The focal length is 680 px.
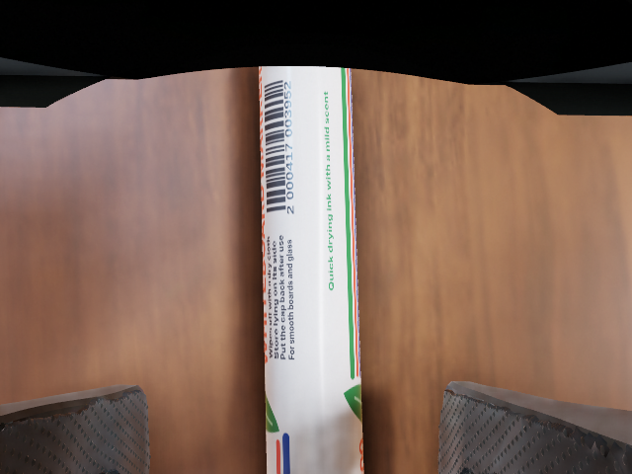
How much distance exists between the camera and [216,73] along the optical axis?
129 millimetres

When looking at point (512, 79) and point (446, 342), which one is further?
point (446, 342)

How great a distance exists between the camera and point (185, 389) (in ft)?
0.409

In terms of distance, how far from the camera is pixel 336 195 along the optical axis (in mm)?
109

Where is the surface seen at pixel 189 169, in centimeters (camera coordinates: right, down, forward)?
(-2.4, -1.3, 12.8)

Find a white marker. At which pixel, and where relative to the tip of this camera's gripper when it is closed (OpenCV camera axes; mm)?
(326, 400), offset (5, -3, 2)

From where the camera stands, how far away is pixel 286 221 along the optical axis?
0.108 metres

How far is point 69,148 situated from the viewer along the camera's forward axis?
132 mm

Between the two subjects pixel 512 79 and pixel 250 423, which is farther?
pixel 250 423

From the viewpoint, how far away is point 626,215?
115 millimetres

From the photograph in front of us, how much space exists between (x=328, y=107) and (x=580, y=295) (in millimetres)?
53

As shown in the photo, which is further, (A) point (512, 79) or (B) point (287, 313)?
(B) point (287, 313)

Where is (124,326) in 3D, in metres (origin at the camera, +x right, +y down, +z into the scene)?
(-0.036, 0.017, 0.127)

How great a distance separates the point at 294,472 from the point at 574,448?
5.9 cm

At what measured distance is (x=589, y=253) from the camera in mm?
116

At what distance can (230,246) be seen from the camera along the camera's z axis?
12.6 centimetres

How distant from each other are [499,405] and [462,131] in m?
0.060

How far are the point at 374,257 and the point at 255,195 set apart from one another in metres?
0.025
